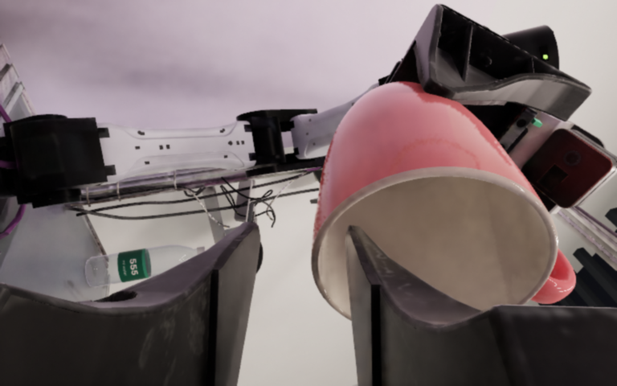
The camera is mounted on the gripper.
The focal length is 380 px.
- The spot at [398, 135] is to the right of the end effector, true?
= Yes.
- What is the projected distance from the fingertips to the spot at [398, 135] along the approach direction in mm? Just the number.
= 16
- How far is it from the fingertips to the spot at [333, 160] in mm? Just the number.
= 28
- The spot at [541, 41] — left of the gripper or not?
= No.
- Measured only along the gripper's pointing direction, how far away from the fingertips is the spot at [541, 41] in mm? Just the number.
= 195
